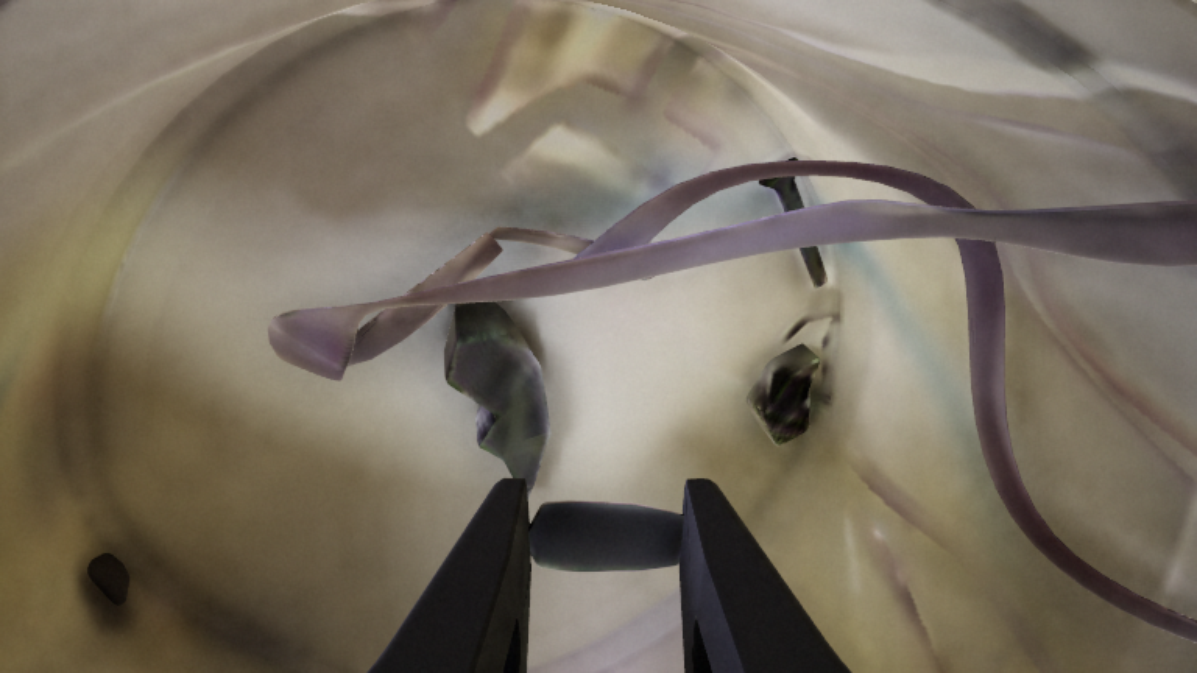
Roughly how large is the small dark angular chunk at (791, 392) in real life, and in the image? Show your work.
Real size ~ 1.6 cm
Endpoints: (759, 425), (819, 364)
Size in the image = sqrt((819 - 759)**2 + (425 - 364)**2) = 86 px
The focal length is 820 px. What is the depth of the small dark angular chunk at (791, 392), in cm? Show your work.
Distance = focal length * real size / size in the image = 820 * 1.6 / 86 = 15.3 cm
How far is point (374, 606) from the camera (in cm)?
14.5
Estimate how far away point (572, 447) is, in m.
0.143
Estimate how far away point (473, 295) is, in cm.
7.0
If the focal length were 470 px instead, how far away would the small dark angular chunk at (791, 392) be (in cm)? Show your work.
Distance = focal length * real size / size in the image = 470 * 1.6 / 86 = 8.7 cm
